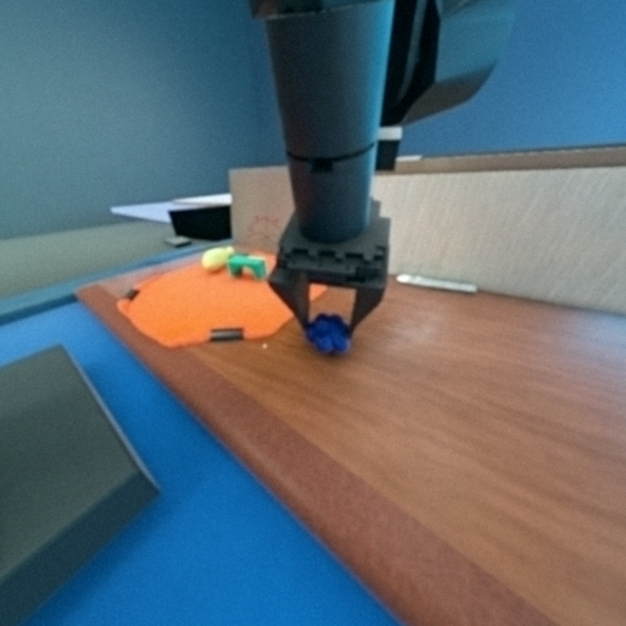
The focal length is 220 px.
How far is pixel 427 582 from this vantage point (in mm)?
97

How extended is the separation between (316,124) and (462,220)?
305 mm

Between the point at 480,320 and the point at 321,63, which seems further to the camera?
the point at 480,320

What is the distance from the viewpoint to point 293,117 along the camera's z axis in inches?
4.50

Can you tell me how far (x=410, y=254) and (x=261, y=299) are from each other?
0.258 meters

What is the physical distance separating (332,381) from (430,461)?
88 millimetres

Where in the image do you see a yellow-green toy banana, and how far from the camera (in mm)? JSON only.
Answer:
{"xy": [210, 257], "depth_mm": 406}

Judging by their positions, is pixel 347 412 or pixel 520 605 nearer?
pixel 520 605

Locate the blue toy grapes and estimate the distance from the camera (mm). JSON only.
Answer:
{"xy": [329, 331], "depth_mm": 221}

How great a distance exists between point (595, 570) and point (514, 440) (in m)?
0.060

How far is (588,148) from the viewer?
0.825ft

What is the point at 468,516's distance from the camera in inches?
4.61

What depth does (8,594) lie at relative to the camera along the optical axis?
0.095 metres

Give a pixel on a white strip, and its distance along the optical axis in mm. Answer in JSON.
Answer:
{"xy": [438, 284], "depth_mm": 355}

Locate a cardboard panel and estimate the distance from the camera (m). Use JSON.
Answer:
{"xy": [616, 153], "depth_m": 0.238}

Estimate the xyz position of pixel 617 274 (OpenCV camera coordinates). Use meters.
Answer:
(0.358, -0.044, 0.267)

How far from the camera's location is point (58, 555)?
4.22 inches

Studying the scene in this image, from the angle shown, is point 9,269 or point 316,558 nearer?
point 316,558

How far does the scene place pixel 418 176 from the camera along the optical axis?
1.106 ft

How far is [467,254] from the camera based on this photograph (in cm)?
33.8

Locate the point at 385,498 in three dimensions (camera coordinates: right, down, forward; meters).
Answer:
(0.041, 0.106, 0.124)
